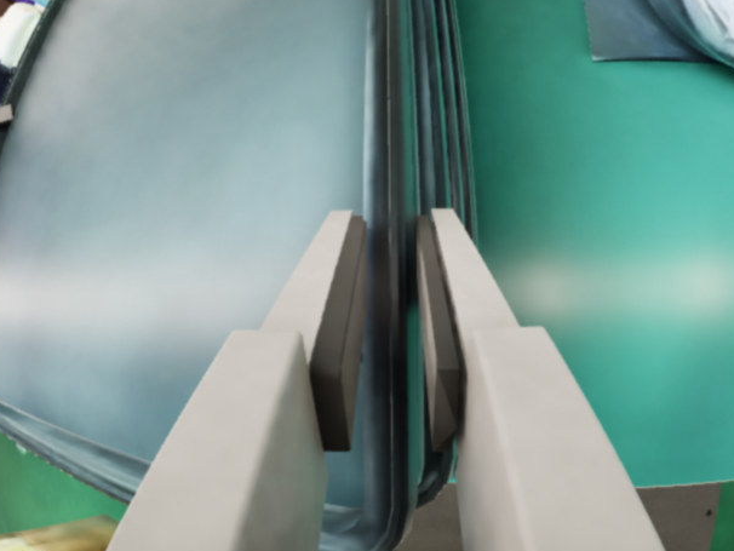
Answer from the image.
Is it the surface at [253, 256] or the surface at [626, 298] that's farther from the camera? surface at [626, 298]
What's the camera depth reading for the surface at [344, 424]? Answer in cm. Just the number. 4
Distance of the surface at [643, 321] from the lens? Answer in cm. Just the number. 18
